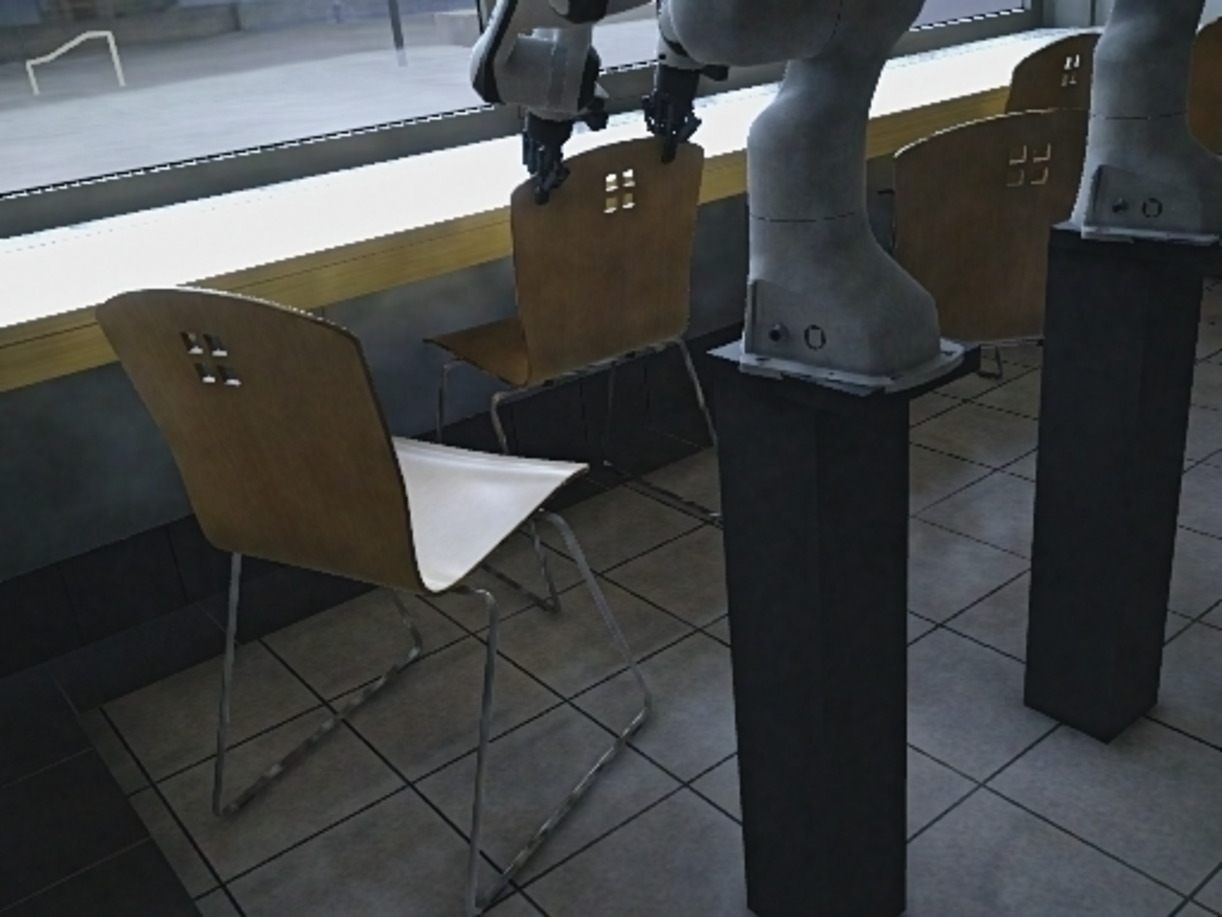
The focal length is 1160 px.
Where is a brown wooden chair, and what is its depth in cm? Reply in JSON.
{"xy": [616, 311], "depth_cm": 213.2}
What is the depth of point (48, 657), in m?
2.22
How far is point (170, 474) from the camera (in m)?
2.28
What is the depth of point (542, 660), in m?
2.06
